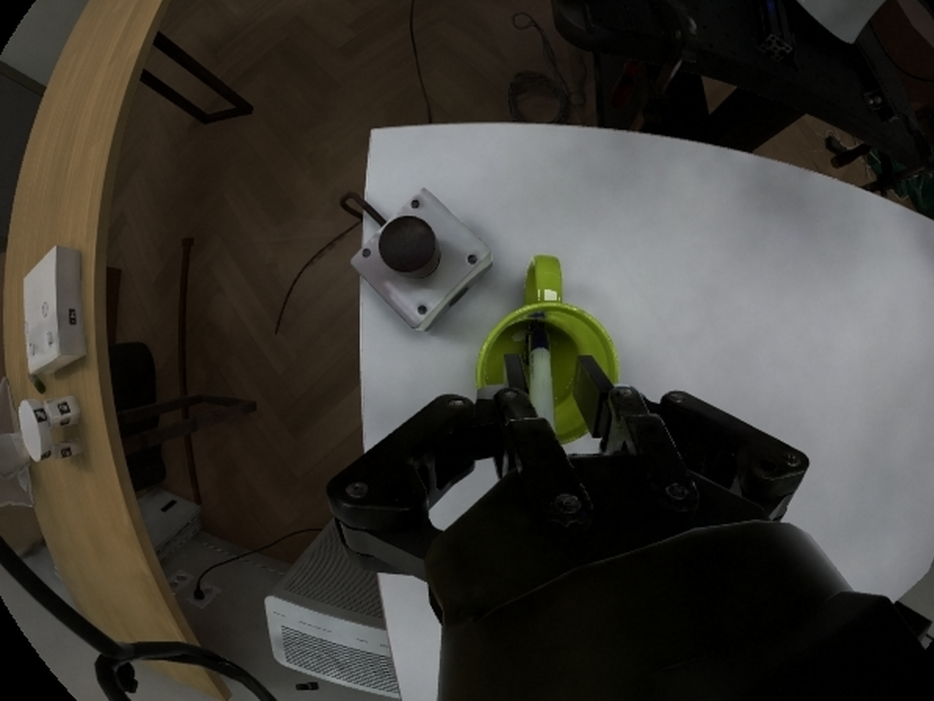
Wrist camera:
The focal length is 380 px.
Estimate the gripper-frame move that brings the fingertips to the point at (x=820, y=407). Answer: Right by 36.1 cm, down by 11.0 cm, forward by 10.8 cm
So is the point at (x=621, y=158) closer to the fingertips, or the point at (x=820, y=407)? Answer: point at (x=621, y=158)
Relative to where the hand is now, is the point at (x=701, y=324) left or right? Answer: right
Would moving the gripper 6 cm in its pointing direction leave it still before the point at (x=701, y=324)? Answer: Yes
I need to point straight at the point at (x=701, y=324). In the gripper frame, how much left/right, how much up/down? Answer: Right by 17.3 cm, down by 2.0 cm
